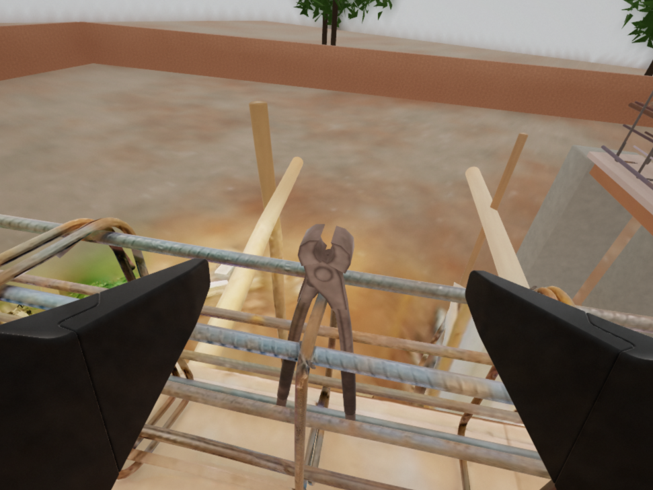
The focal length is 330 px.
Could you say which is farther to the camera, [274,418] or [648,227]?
[648,227]

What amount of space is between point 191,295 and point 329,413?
33.7 cm

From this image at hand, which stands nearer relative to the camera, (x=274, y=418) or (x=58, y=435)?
(x=58, y=435)

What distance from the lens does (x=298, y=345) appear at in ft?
0.66

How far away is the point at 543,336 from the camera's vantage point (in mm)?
76

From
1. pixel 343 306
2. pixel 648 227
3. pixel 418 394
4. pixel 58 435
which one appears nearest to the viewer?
pixel 58 435

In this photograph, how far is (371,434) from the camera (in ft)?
0.76

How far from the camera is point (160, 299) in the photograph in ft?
0.26

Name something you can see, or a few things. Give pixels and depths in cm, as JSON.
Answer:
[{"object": "pale wooden pole", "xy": [255, 239], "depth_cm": 104.9}, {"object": "dark rebar cage", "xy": [645, 108], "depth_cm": 107.4}]

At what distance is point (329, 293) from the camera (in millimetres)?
209

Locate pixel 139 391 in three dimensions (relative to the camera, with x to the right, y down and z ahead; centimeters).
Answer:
(-4.3, 3.4, 7.5)

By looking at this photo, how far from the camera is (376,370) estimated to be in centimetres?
19.2

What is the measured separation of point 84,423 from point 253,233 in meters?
1.04

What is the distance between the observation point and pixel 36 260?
23.7 cm

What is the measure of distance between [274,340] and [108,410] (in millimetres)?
139

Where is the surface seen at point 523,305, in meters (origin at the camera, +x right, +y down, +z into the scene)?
(0.050, 0.015, 0.082)

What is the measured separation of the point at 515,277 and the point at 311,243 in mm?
992

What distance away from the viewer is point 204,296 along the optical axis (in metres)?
0.10
